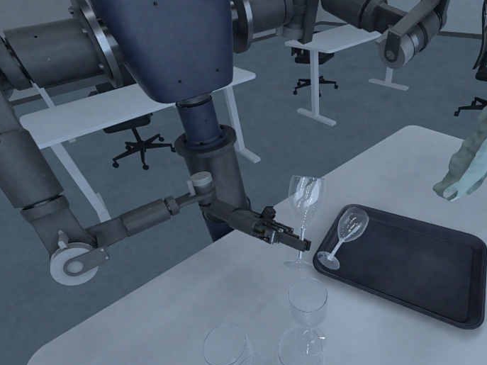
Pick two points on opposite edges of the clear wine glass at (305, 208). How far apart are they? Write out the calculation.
Real span ≈ 6.3 cm
Opposite edges: (290, 207), (320, 210)
Apparent span = sqrt((320 - 290)^2 + (210 - 207)^2) = 30 px
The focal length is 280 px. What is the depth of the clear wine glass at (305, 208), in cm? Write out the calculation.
Depth = focal length * real span / apparent span = 280 * 6.3 / 30 = 58.8 cm
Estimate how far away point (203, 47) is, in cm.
64.3
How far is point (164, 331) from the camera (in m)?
0.693
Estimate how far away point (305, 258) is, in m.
0.821
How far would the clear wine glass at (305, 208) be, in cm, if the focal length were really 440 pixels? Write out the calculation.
Depth = focal length * real span / apparent span = 440 * 6.3 / 30 = 92.4 cm
